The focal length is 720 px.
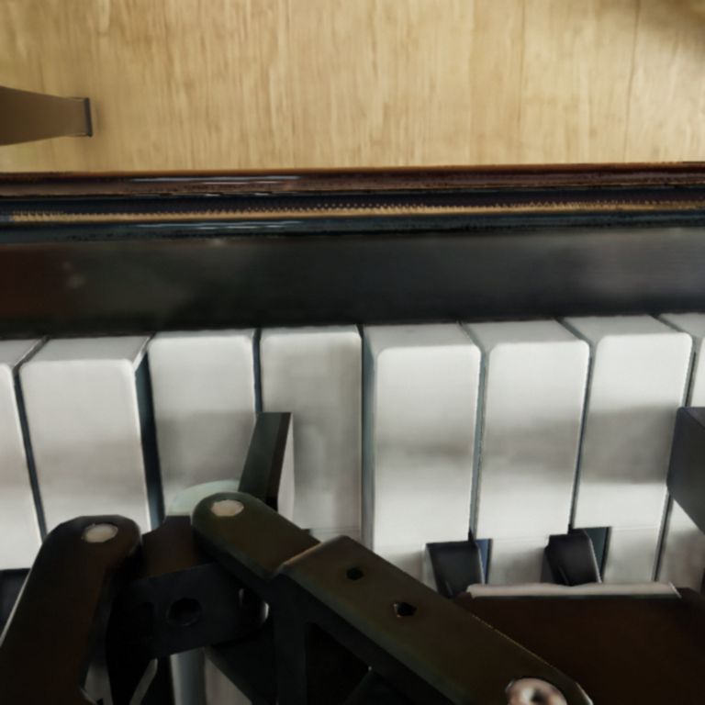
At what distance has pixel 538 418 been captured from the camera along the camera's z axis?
0.155m

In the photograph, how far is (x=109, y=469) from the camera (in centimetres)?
15.0

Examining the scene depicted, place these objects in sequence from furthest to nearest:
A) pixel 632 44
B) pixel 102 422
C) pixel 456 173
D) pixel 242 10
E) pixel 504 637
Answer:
pixel 632 44
pixel 242 10
pixel 456 173
pixel 102 422
pixel 504 637

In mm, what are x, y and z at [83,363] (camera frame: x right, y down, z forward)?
(-53, 2, 141)

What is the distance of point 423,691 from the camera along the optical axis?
0.250 ft

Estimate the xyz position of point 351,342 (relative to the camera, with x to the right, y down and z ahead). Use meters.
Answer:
(0.000, -0.002, 0.155)

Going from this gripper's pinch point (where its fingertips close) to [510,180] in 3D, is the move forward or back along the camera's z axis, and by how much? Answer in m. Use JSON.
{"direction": "forward", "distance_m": 0.036}

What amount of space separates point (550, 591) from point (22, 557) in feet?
0.377

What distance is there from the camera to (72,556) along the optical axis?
101 mm

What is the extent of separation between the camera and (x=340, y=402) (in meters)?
0.159

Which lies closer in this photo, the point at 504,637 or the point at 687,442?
the point at 504,637

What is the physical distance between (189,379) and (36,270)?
0.040 meters

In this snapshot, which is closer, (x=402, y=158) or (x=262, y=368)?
(x=262, y=368)

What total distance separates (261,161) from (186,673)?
0.751 metres

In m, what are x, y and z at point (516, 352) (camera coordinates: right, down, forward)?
(0.034, 0.000, 0.149)

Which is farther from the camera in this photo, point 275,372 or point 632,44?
point 632,44

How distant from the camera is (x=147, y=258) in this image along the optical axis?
0.508 ft

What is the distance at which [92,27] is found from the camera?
796 millimetres

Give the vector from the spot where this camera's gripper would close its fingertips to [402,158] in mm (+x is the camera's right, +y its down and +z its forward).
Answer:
(32, -254, 698)

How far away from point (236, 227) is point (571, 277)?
7.7 cm

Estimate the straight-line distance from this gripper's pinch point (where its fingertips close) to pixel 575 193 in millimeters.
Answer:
72

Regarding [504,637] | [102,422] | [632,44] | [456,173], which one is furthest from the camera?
[632,44]

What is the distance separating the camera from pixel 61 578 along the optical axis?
0.097m

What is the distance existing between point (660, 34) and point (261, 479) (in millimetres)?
919

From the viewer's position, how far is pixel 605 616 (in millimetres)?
93

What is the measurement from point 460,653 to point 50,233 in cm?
12.0

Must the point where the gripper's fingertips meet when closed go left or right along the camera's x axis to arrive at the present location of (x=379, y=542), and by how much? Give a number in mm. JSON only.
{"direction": "left", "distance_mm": 23}
